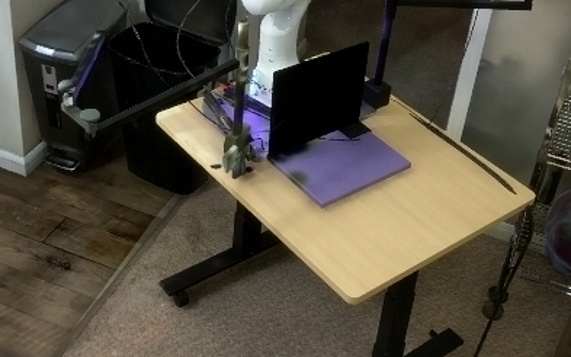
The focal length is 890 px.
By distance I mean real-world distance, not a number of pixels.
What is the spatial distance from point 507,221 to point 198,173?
1.200m

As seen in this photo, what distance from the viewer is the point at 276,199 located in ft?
7.835

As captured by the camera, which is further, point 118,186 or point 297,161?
point 118,186

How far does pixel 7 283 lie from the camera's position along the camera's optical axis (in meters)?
3.080

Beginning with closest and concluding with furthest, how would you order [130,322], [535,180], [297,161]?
1. [297,161]
2. [535,180]
3. [130,322]

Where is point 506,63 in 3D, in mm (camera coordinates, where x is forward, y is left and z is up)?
(3045, -758, 396)

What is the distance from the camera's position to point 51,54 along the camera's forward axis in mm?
3098

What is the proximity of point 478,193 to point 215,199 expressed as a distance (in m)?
1.315

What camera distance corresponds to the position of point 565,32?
2900 millimetres

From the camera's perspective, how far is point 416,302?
317.0 centimetres

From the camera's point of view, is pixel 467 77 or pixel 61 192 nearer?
pixel 467 77

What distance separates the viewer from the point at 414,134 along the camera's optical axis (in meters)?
2.664

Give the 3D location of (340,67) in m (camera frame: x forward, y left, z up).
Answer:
(2.467, -0.154, 0.309)

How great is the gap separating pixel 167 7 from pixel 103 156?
700 millimetres

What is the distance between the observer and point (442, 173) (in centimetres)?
252.6

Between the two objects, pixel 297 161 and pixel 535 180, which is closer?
pixel 297 161

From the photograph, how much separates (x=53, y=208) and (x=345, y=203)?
4.735 ft

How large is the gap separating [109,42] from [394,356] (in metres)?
1.524

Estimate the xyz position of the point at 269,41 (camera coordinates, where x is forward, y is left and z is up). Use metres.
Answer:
(2.559, 0.046, 0.397)

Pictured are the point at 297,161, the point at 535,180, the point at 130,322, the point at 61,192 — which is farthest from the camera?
the point at 61,192

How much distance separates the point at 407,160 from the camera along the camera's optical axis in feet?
8.293

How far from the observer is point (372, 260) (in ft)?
7.331

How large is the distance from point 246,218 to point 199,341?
0.434m
